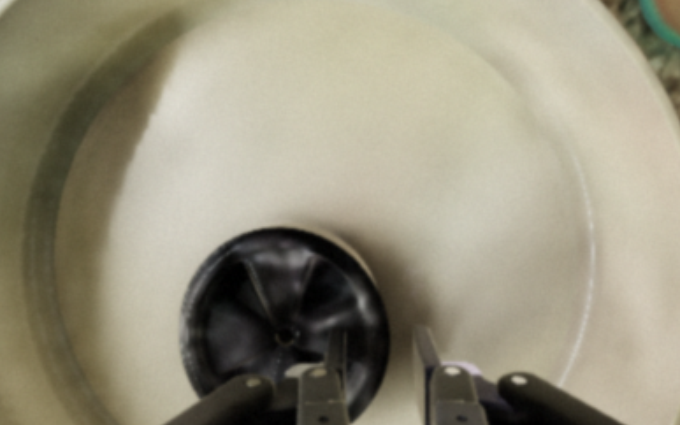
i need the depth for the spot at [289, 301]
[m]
0.182m.

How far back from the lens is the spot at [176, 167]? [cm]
20.2cm.

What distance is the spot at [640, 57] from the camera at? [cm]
13.8cm.

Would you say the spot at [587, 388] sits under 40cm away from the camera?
Yes.

